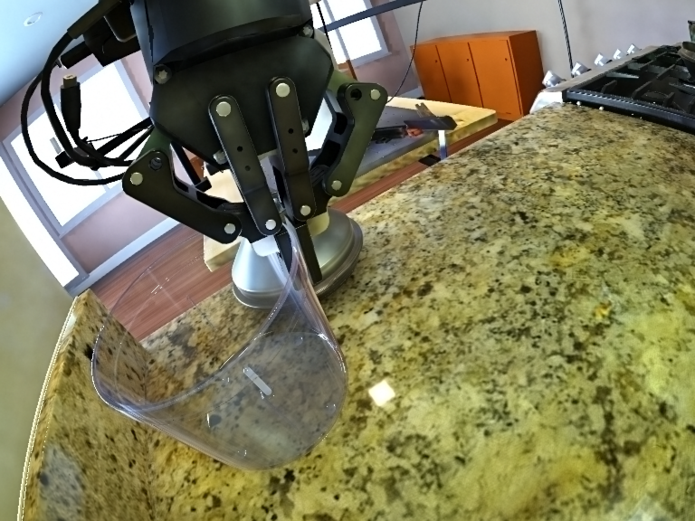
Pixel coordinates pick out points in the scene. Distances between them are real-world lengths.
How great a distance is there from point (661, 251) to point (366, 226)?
0.979ft

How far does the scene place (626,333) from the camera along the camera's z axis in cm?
17.0

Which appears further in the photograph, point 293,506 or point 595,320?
point 595,320

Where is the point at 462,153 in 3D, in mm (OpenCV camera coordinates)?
(160, -149, 443)

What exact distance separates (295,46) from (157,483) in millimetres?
304

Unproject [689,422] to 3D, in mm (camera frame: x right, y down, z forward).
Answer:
(192, 91, 108)

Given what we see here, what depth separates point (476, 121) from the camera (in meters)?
0.666

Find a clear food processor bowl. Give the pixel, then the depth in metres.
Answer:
(201, 322), 0.239 metres

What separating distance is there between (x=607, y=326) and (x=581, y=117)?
0.409 meters

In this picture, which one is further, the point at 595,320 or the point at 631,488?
the point at 595,320

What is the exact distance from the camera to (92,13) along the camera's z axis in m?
0.086

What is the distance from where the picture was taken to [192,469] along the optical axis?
206mm

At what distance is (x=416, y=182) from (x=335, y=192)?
282mm

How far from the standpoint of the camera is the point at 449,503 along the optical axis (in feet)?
0.471

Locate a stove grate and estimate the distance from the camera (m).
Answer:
[671, 116], 0.311 m

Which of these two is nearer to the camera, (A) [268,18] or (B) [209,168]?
(A) [268,18]

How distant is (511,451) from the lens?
0.152 m

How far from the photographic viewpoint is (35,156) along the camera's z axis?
15.9 centimetres

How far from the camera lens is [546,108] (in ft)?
1.592
